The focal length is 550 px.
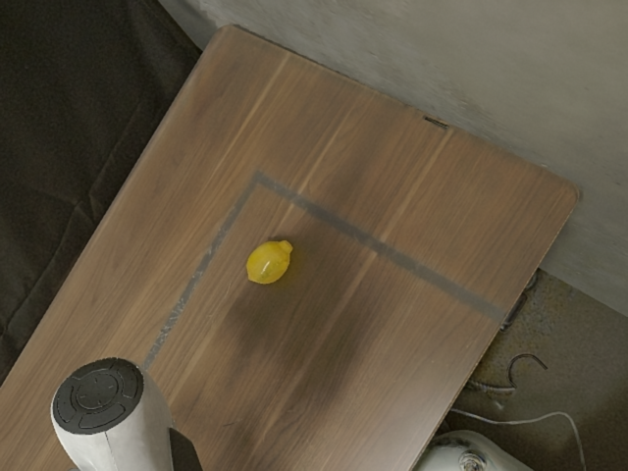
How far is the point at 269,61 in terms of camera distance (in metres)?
1.03

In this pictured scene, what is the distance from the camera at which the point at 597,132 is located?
2.022 feet

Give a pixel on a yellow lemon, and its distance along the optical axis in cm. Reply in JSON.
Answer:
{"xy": [273, 259], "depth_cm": 88.7}

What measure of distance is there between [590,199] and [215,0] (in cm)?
74.1

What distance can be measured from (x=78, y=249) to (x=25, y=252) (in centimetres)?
11.5

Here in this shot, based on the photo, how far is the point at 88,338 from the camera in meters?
1.05

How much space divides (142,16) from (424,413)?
822mm

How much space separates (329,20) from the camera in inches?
30.71

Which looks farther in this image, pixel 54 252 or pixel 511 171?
pixel 54 252

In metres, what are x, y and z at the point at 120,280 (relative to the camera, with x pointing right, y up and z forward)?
(-0.370, -0.085, 1.051)

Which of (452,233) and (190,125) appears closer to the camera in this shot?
(452,233)

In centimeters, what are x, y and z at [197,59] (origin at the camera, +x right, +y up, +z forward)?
(-23.7, 35.8, 111.9)

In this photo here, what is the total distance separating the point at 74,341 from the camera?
3.475 ft

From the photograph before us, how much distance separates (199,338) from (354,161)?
1.342 ft

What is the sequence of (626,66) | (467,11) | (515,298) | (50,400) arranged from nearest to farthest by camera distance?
(626,66)
(467,11)
(515,298)
(50,400)

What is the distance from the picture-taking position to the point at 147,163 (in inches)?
42.68

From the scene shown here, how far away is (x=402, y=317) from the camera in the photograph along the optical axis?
2.789 ft

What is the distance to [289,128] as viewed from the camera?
38.89 inches
